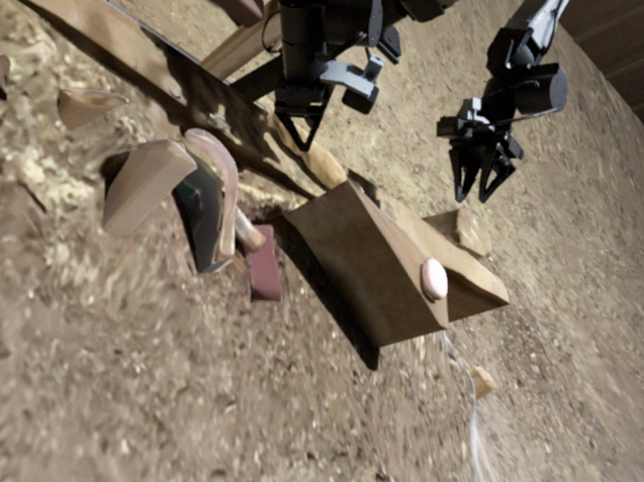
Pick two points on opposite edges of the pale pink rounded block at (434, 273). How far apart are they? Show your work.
Actual span ≈ 6.1 cm
Edges: (434, 259), (434, 299)
Apparent span = 299 − 259 = 40 px
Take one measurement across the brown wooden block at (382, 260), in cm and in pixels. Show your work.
Actual span ≈ 13.7 cm
Edges: (337, 291), (412, 240)
Apparent span = √((412 − 337)² + (291 − 240)²) = 91 px
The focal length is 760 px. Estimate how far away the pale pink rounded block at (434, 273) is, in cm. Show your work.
Depth = focal length × actual span / apparent span = 760 × 6.1 / 40 = 115.9 cm
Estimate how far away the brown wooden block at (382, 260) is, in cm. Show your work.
Depth = focal length × actual span / apparent span = 760 × 13.7 / 91 = 114.4 cm
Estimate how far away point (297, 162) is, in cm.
112.5
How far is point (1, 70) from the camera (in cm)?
75.8
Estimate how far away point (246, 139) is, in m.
1.035
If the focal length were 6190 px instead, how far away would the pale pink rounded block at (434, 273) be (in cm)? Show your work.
Depth = focal length × actual span / apparent span = 6190 × 6.1 / 40 = 944.0 cm
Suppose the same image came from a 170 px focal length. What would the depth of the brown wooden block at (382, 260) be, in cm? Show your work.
Depth = focal length × actual span / apparent span = 170 × 13.7 / 91 = 25.6 cm
